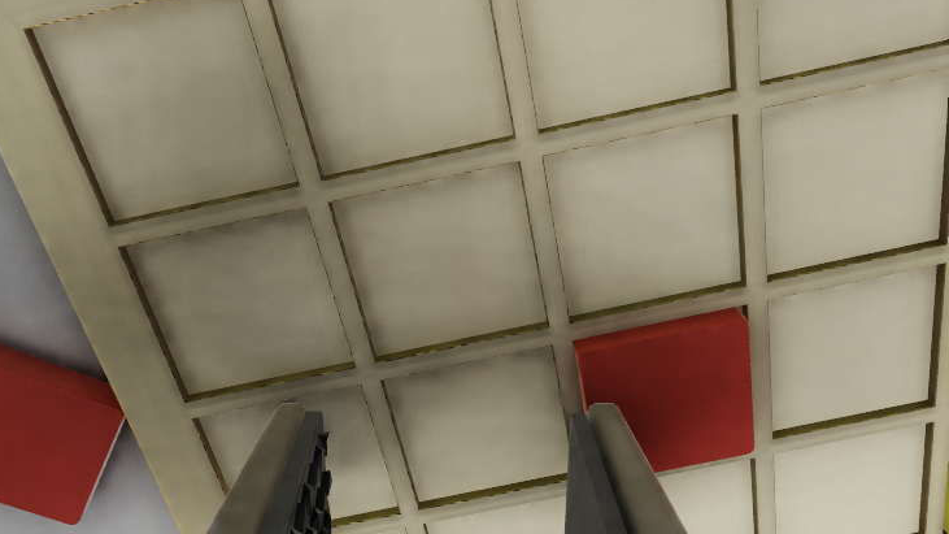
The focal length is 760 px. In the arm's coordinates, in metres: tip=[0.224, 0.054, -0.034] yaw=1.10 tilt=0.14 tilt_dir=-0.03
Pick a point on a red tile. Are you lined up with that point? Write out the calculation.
Red tile: pixel (690, 368)
Spot straight below the gripper: (440, 408)
Offset right in the image ~ 0.037 m
Offset up in the image ~ 0.010 m
Image right, in the arm's axes = (cos(yaw), sin(yaw)) = (cos(1.10), sin(1.10)) = (0.454, 0.891)
Image up, in the arm's axes = (-sin(yaw), cos(yaw)) = (-0.891, 0.454)
Move = offset right * image right + offset up * image up = 0.037 * (0.454, 0.891) + 0.010 * (-0.891, 0.454) = (0.008, 0.038) m
New position = tip + move = (0.224, 0.054) + (0.008, 0.038) = (0.232, 0.092) m
Length of the move = sqrt(0.008**2 + 0.038**2) = 0.039 m
Lined up (within 0.02 m)? 0.039 >= 0.02, so no
